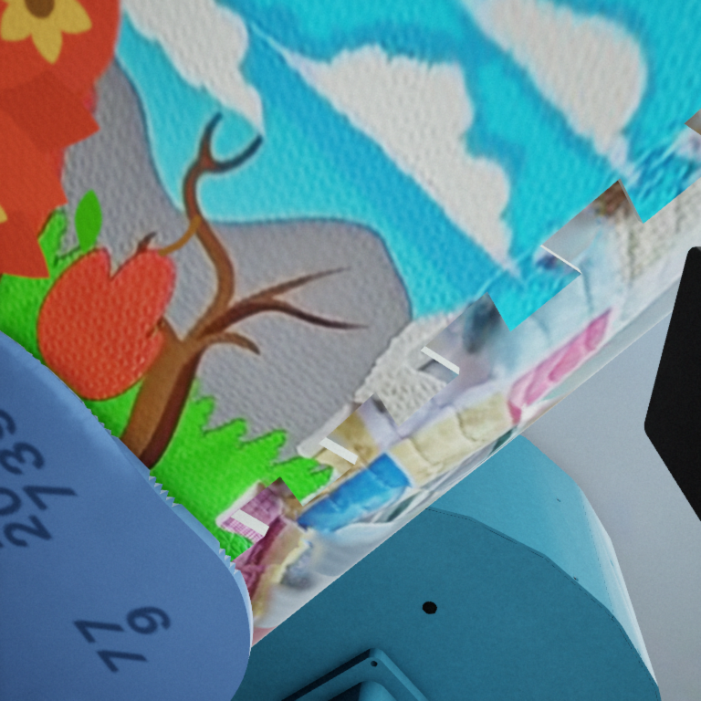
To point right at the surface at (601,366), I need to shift 12.3 centimeters to the right and 13.5 centimeters down.
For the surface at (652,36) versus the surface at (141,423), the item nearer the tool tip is the surface at (652,36).
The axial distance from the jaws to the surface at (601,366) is 21.8 centimeters.
